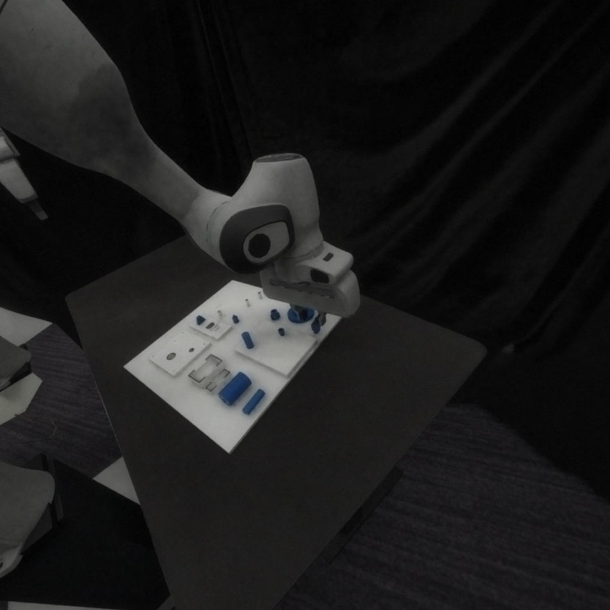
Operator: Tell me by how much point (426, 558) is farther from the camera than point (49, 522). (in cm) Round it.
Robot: 47cm.
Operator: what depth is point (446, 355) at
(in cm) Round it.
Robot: 52cm.
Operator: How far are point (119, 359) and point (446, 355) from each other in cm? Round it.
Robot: 73cm.
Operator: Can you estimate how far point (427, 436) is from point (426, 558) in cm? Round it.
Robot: 41cm.
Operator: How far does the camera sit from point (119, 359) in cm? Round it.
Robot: 64cm.
